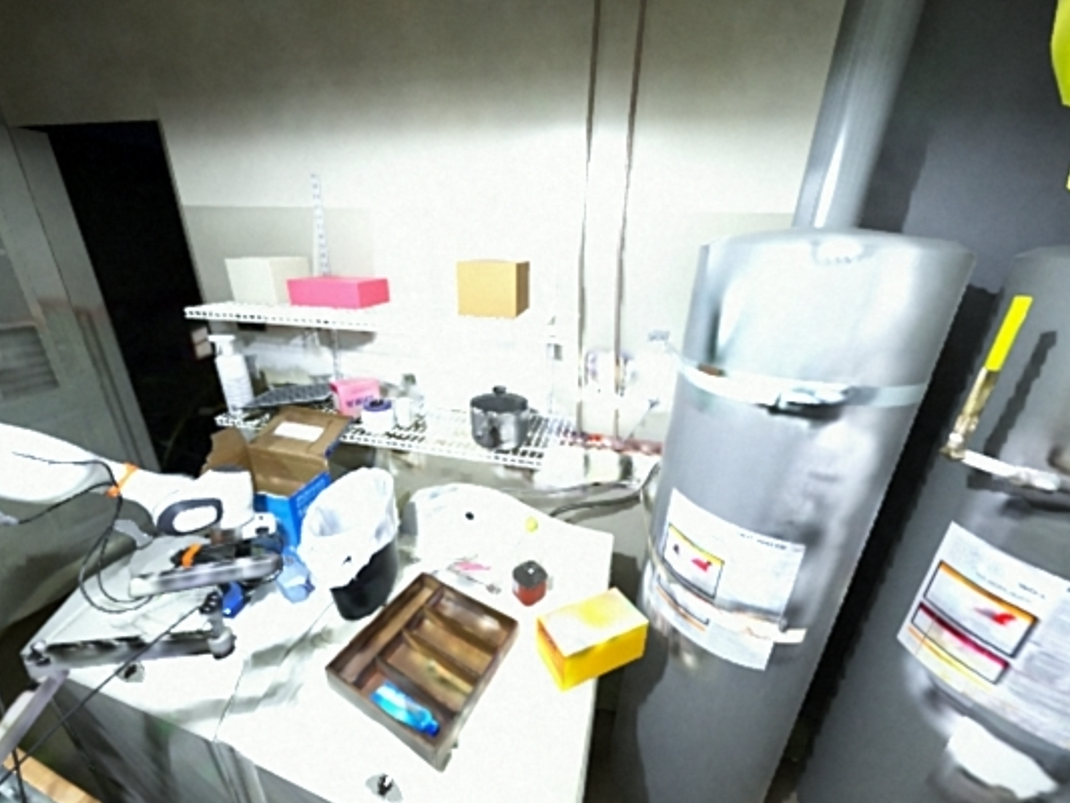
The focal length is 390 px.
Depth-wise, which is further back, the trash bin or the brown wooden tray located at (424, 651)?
The trash bin
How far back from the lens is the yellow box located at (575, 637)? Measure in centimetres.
82.6 centimeters
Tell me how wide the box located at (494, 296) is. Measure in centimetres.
16.0 centimeters
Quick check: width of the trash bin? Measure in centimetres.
23.4 centimeters
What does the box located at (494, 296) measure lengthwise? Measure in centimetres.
22.5 centimeters
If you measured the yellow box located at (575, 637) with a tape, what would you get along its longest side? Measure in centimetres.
24.4 centimeters
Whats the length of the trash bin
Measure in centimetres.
35.6 centimeters
